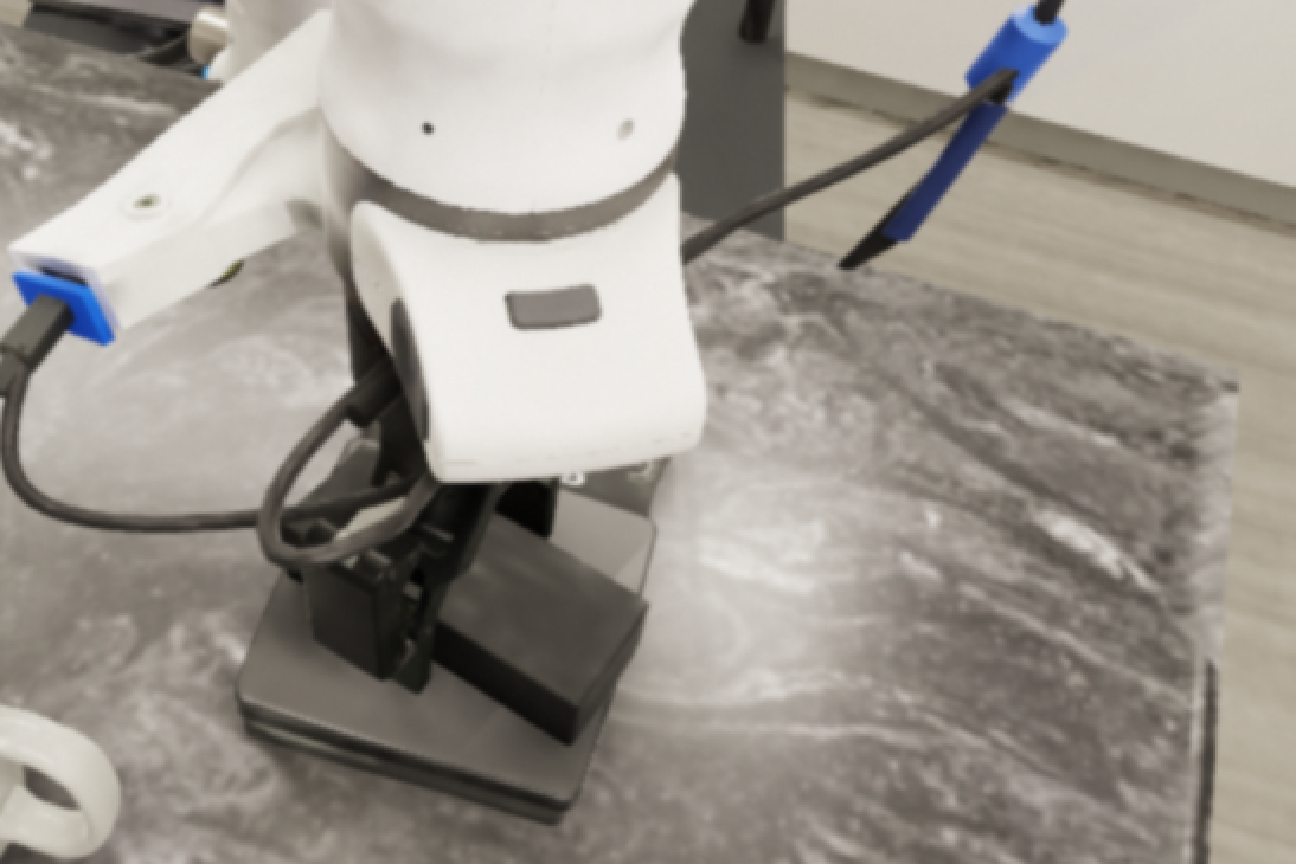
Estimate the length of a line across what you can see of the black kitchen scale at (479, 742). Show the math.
Actual size: about 12.6 cm
Edge pixels: (249, 647), (589, 767)
Size in pixels = sqrt((589 - 249)^2 + (767 - 647)^2) = 361 px
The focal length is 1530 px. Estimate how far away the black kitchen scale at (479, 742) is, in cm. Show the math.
Depth = focal length * actual size / size in pixels = 1530 * 12.6 / 361 = 53.4 cm
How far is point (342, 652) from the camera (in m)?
0.461
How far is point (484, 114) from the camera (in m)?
0.324
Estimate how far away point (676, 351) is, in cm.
34.7
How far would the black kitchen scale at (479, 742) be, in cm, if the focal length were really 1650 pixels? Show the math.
Depth = focal length * actual size / size in pixels = 1650 * 12.6 / 361 = 57.6 cm
